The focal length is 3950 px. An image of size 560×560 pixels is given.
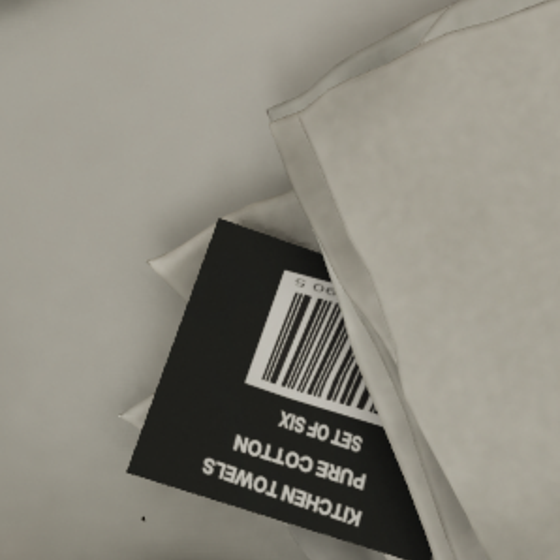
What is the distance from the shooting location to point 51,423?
37.12 inches

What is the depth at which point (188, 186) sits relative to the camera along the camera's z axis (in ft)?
3.08

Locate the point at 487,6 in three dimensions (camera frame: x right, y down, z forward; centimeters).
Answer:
(4.6, -6.1, 87.6)

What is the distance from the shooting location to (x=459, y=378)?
861 millimetres

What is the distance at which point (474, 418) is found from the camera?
85.9 centimetres

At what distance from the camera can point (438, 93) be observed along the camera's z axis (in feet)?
2.87

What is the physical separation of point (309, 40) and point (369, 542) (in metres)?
0.13

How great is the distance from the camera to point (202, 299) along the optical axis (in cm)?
88.8

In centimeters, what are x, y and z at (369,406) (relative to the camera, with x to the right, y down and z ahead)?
(2.0, 2.8, 88.4)

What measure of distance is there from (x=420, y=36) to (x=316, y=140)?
3.3cm

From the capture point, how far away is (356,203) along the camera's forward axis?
0.88 metres

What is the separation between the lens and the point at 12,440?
3.097 feet

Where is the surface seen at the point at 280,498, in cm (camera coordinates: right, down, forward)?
(0.0, 4.9, 87.6)

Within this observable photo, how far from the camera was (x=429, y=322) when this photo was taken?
86.5 centimetres

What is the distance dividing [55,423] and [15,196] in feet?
0.18
